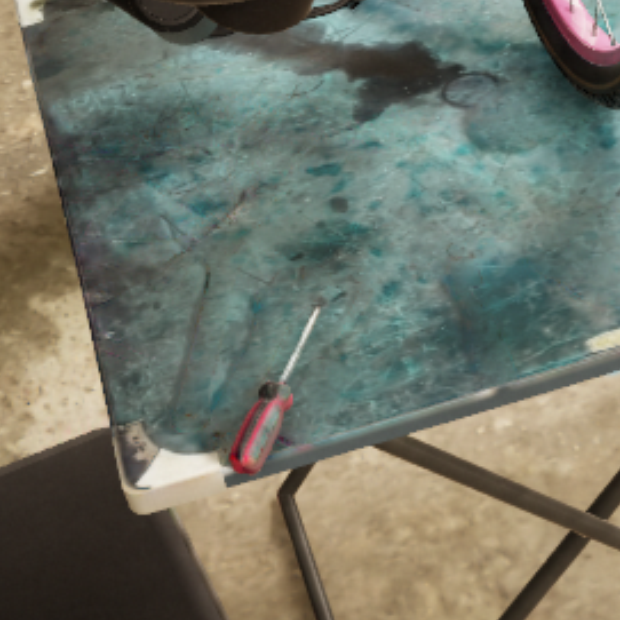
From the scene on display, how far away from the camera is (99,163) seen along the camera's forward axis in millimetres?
1511

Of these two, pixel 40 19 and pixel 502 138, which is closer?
pixel 502 138

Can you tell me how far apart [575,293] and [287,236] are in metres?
0.259

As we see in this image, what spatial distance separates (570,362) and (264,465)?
9.41 inches

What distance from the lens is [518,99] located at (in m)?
1.482

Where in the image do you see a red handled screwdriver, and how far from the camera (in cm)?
[280, 399], 121.1 cm

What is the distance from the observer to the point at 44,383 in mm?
2373

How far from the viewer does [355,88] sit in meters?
1.538

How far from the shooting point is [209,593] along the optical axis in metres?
1.724

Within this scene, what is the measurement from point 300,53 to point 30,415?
0.918 meters

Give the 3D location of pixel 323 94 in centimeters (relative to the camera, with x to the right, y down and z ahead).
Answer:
(1.3, -19.8, 153.8)

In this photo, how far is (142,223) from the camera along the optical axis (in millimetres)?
1436

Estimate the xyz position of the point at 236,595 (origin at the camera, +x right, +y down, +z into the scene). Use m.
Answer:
(-0.091, 0.355, 2.022)

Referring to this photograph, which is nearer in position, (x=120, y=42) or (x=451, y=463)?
(x=451, y=463)

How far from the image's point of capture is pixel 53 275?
8.391 feet

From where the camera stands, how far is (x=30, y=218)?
105.69 inches

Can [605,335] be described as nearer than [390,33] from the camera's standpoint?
Yes

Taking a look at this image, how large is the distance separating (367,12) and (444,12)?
0.254 ft
